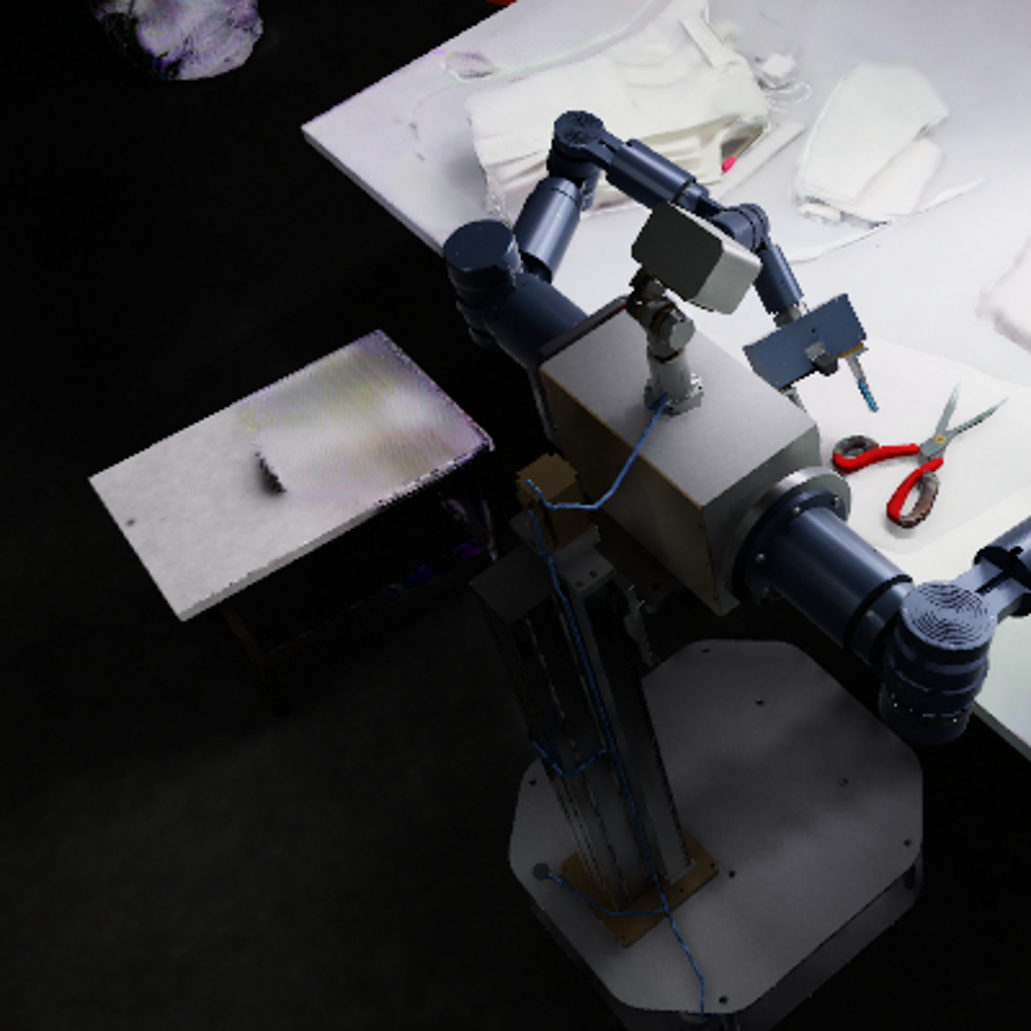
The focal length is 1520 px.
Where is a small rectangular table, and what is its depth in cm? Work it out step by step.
Location: (292, 439)
Endpoints: (172, 608), (453, 402)
Apparent span = √((453 − 172)² + (608 − 402)²) = 348 px
Real span ≈ 64.4 cm
Distance from the camera = focal length × real span ÷ apparent span = 1520 × 64.4 ÷ 348 = 281.3 cm
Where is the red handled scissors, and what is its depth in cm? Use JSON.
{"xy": [849, 449], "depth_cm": 219.5}
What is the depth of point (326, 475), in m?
2.855
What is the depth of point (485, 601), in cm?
170.2
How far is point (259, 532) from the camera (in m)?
2.795
